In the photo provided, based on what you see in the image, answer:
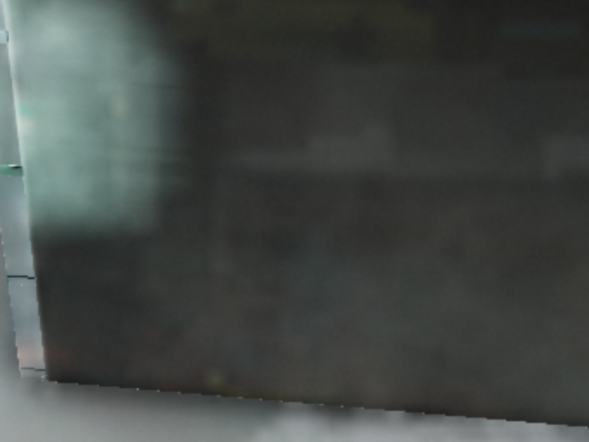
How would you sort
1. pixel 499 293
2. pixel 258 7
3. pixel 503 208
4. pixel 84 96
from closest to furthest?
pixel 258 7, pixel 84 96, pixel 503 208, pixel 499 293

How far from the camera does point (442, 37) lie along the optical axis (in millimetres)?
278

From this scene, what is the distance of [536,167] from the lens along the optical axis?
0.306 m

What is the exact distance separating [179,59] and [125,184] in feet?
0.122

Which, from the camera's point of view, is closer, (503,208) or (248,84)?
(248,84)

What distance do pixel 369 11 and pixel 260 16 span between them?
1.5cm

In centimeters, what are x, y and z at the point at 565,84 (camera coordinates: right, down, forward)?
(3.9, -2.0, 28.6)

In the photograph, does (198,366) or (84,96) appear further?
(198,366)

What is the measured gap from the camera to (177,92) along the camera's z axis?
0.294 m

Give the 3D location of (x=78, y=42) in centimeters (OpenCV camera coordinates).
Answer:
(-3.1, -2.6, 28.5)

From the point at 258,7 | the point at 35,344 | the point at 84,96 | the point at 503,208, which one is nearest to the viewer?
the point at 258,7

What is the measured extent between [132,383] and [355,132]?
101 mm

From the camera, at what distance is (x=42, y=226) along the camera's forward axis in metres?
0.331

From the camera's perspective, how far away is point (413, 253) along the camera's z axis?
33.1 cm

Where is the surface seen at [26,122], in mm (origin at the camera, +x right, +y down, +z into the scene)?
(-41, -15, 304)

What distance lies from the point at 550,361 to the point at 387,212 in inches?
2.33

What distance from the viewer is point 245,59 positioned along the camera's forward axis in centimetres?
28.6

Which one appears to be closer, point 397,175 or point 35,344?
point 397,175

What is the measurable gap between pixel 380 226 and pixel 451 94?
1.58 inches

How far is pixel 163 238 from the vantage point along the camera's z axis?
0.332m

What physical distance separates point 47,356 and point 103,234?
0.050m

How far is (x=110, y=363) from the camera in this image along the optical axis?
37.4 cm

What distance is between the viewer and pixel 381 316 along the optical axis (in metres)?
0.351
